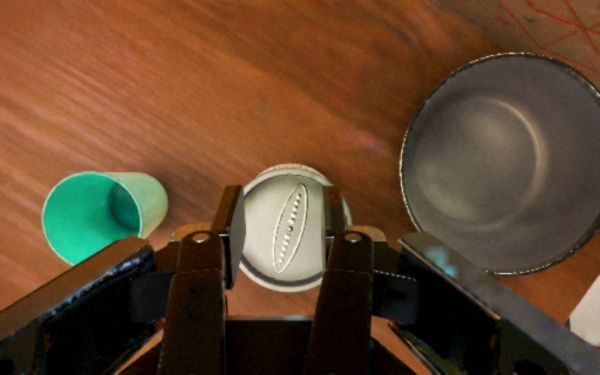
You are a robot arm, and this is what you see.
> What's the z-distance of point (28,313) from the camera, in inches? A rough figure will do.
4 inches
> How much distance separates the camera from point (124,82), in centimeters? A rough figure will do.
28 centimeters
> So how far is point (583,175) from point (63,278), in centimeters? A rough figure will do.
27 centimeters
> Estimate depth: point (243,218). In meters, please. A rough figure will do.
0.17 meters
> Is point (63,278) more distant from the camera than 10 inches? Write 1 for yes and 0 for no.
0
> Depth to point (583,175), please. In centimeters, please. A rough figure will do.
26 centimeters
